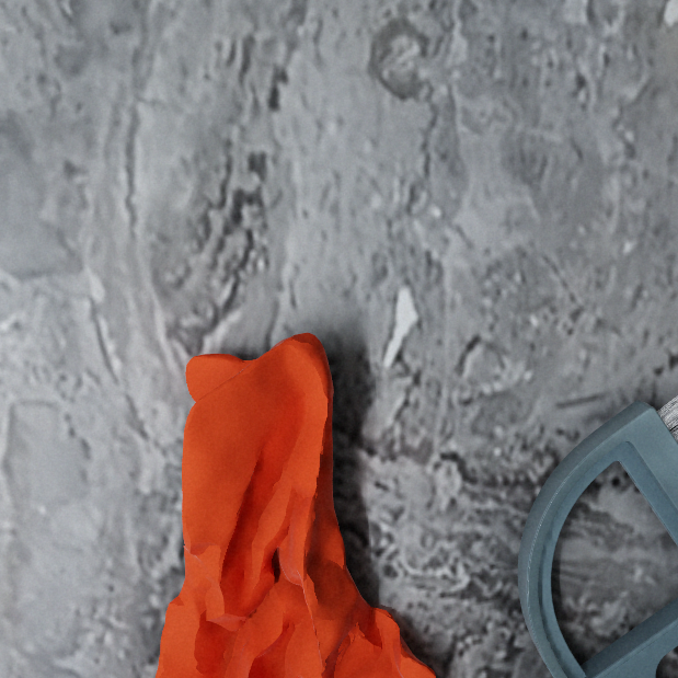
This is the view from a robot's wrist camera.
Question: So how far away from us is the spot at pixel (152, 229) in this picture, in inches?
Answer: 7.2 inches

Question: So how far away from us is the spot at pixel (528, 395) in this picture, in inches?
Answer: 7.6 inches

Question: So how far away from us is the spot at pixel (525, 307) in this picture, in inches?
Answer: 7.5 inches

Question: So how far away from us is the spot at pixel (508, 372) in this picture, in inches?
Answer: 7.5 inches

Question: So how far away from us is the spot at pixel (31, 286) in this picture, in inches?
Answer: 7.3 inches

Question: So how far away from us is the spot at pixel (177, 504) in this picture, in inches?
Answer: 7.5 inches

